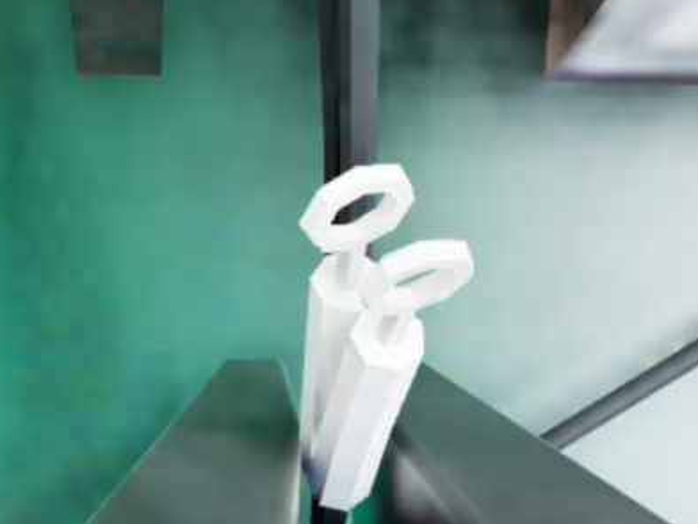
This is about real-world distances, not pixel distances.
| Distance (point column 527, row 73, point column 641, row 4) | 1.3 in |
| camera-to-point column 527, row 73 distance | 5.0 in |
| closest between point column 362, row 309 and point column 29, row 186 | point column 362, row 309 |
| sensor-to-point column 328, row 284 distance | 3.2 in |
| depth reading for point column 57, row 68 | 4.8 in |
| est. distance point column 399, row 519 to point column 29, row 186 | 1.7 in |
